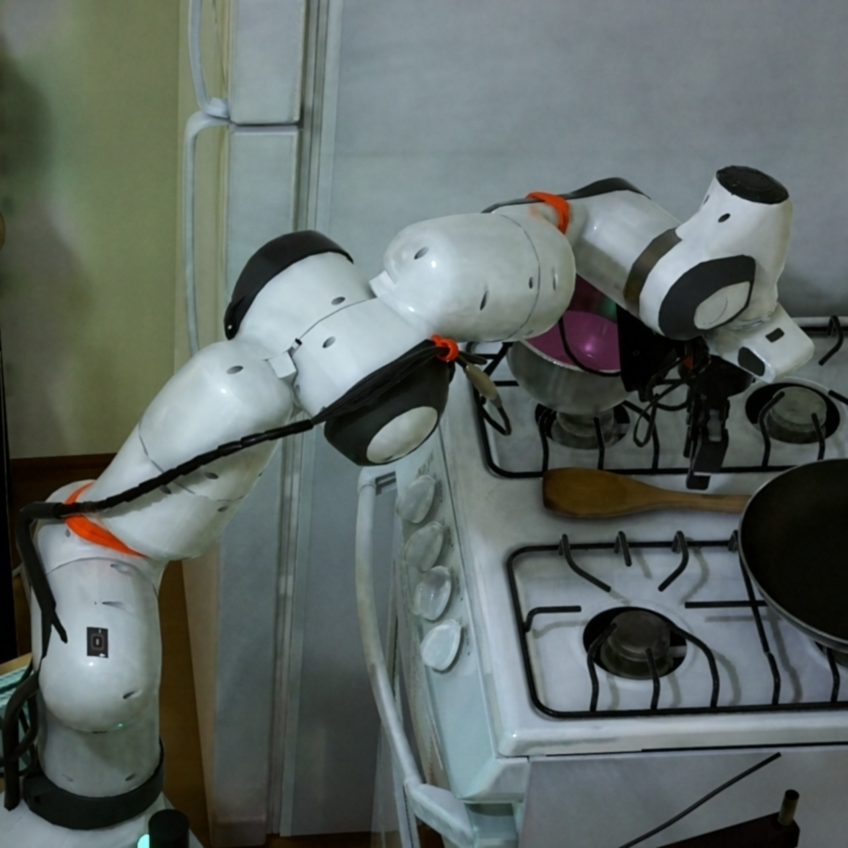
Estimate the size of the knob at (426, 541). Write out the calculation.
Actual size: about 5.2 cm
Edges: (413, 567), (436, 522)
Size in the image = sqrt((436 - 413)^2 + (567 - 522)^2) = 51 px
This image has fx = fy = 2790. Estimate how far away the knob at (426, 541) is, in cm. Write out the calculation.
Depth = focal length * actual size / size in the image = 2790 * 5.2 / 51 = 284.5 cm
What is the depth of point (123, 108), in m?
3.804
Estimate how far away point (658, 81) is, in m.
2.914
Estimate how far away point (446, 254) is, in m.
2.287
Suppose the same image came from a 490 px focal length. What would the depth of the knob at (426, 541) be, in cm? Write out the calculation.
Depth = focal length * actual size / size in the image = 490 * 5.2 / 51 = 50.0 cm
